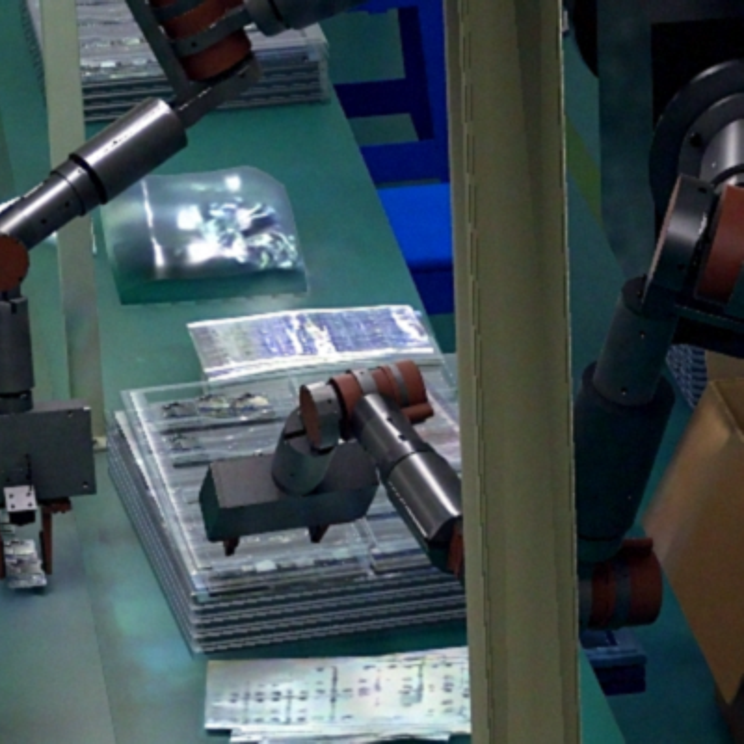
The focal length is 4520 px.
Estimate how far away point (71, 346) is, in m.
4.482
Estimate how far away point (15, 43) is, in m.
5.767
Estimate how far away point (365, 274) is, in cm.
491.7
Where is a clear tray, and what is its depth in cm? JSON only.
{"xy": [253, 590], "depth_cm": 401.9}
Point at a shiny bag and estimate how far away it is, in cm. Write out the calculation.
Pixel: (157, 250)
Opposite edges: (106, 245), (295, 227)
Size in the image = √((295 - 106)² + (245 - 227)²) = 190 px
Real size ≈ 20.9 cm
Depth = focal length · real size / size in the image = 4520 · 20.9 / 190 = 497.2 cm
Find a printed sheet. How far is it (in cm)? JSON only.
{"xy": [397, 679], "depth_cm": 396.0}
